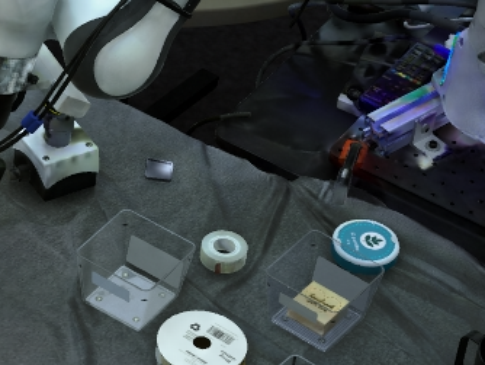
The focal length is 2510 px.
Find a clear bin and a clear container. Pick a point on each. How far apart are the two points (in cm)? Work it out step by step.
Clear bin: at (344, 262), depth ~ 280.8 cm
Clear container: at (132, 294), depth ~ 273.5 cm
Difference in the image plane ~ 24.0 cm
Depth difference = 280.8 - 273.5 = 7.3 cm
Straight-line distance = sqrt(difference in the image plane**2 + depth difference**2) = sqrt(24.0**2 + 7.3**2) = 25.1 cm
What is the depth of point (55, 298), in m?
2.810
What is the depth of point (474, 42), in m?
2.917
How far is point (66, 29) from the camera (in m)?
2.576
